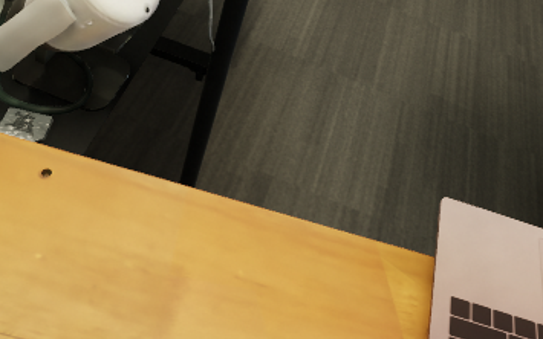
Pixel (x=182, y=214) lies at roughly 466 mm from the camera.
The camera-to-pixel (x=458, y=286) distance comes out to 479 mm.
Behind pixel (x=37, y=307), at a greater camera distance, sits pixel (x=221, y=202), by 79 mm.
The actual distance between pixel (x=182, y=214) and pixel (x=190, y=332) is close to 91 mm.
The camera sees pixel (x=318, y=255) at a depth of 475 mm.
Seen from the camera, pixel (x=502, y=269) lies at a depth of 501 mm.
